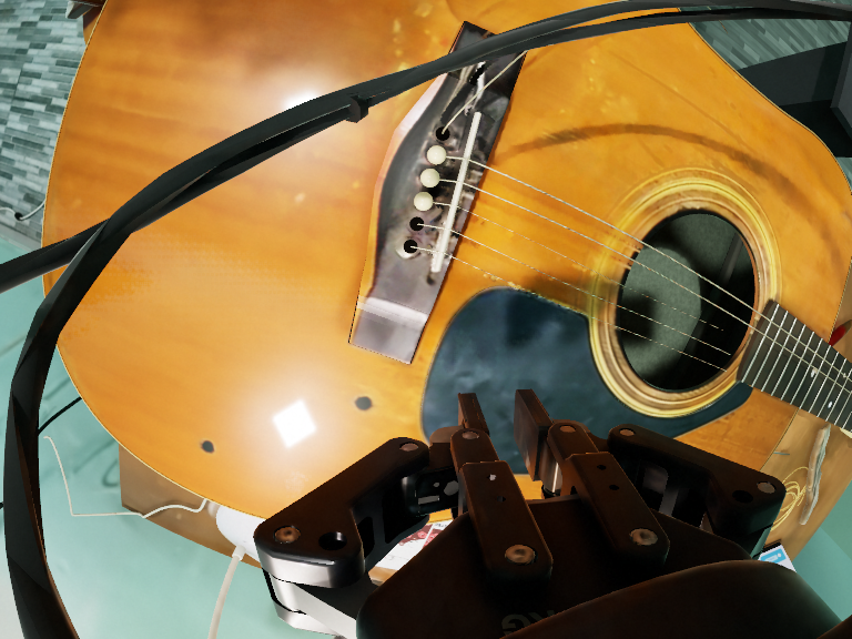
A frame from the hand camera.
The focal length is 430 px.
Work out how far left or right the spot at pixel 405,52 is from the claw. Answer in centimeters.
3.7 centimeters to the left.
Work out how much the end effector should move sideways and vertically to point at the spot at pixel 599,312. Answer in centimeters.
5.8 centimeters to the right, then 3.5 centimeters up.
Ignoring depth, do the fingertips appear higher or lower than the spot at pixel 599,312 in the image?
Lower.
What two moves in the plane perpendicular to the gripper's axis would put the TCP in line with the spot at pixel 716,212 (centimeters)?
12.8 centimeters to the right, then 9.0 centimeters up.
